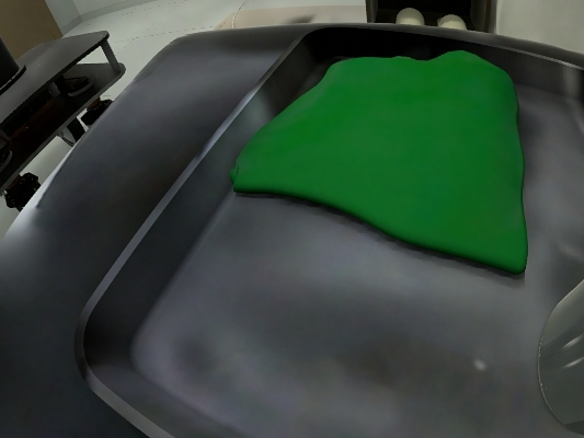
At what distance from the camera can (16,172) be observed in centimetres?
50.0

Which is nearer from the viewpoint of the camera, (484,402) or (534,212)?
(484,402)

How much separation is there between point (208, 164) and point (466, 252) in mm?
98

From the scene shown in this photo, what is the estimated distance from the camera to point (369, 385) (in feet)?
0.285

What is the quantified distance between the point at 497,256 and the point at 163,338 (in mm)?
111

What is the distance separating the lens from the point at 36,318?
0.119 metres

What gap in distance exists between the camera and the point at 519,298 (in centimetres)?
9.2

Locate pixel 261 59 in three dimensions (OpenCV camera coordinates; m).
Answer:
(-0.019, -0.107, 0.210)

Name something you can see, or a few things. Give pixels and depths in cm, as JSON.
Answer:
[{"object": "green cloth", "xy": [449, 136], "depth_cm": 11.5}]

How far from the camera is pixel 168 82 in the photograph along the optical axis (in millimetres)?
212

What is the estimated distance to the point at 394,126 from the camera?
0.404 feet

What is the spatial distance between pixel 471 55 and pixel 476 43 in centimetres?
1.6

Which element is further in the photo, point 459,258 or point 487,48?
point 487,48

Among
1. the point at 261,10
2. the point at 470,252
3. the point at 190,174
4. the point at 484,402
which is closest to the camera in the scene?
the point at 484,402

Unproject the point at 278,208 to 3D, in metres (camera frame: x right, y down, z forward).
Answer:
(-0.005, -0.004, 0.129)

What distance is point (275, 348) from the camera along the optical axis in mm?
97

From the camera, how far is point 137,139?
0.177 m
